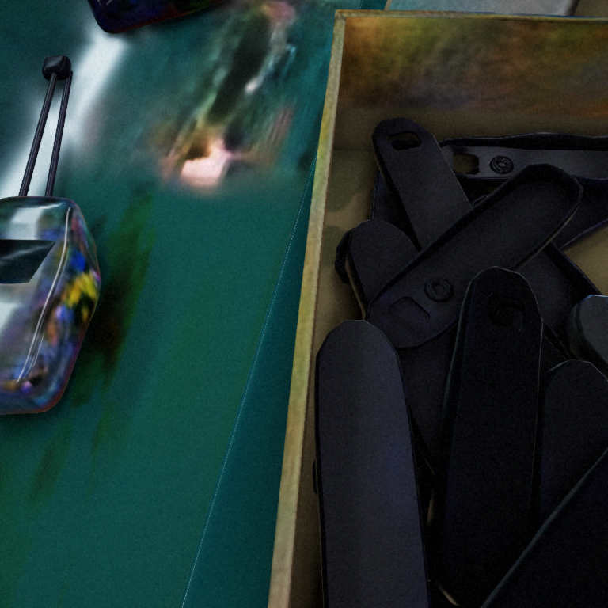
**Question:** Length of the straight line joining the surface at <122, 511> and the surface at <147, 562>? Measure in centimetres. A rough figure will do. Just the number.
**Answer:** 2

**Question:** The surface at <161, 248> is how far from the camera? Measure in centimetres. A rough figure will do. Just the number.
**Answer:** 29

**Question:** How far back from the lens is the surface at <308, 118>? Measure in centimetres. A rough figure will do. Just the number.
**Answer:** 33

